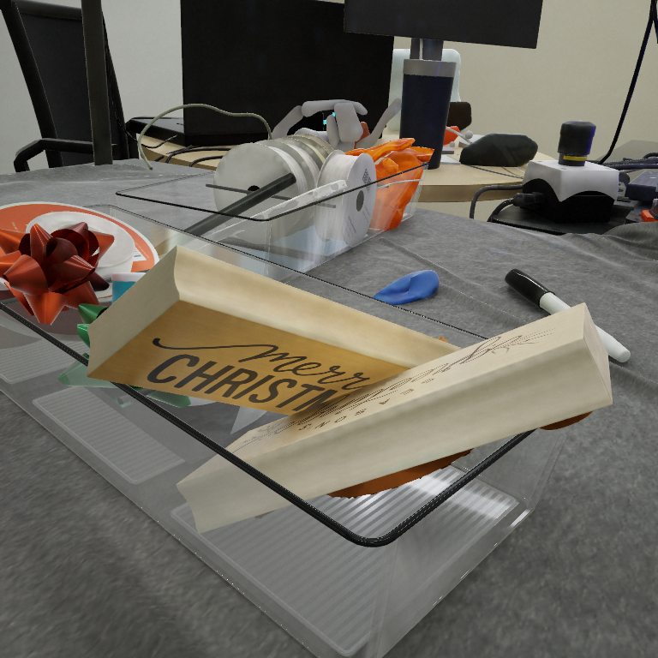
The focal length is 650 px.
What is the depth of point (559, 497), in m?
0.261
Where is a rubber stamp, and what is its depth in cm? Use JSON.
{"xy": [400, 414], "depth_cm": 18.0}
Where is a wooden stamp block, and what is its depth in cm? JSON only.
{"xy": [216, 310], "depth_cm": 17.5}
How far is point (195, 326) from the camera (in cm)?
18.0
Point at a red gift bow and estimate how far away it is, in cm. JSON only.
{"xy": [64, 255], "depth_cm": 27.1}
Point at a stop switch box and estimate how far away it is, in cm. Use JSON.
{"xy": [550, 188], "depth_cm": 72.8}
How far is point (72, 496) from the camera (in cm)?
24.4
